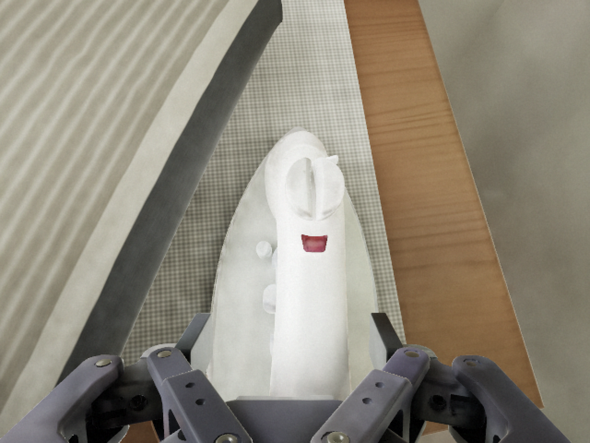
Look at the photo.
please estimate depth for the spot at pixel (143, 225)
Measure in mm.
188 mm

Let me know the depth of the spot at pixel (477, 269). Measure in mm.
316 mm

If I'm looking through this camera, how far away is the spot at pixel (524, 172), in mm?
620 mm

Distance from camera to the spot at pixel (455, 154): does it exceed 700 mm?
no

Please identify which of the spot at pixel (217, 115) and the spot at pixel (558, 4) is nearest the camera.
the spot at pixel (217, 115)

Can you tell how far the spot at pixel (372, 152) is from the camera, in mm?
337 mm

